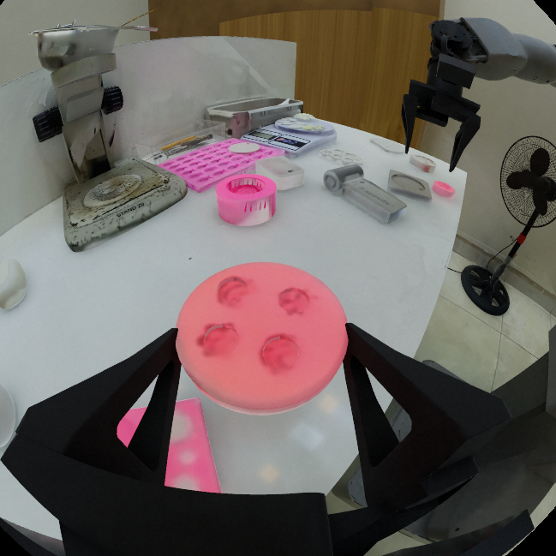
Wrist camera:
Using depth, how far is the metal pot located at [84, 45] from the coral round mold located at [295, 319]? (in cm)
roughly 36.3 cm
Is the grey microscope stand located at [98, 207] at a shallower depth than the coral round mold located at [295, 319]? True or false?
false
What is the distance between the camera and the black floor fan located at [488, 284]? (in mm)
roughly 1219 mm
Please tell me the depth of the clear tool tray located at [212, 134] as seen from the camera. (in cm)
roughly 47.4 cm
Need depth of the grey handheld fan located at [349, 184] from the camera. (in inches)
roughly 13.6 in
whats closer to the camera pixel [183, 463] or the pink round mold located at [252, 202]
pixel [183, 463]
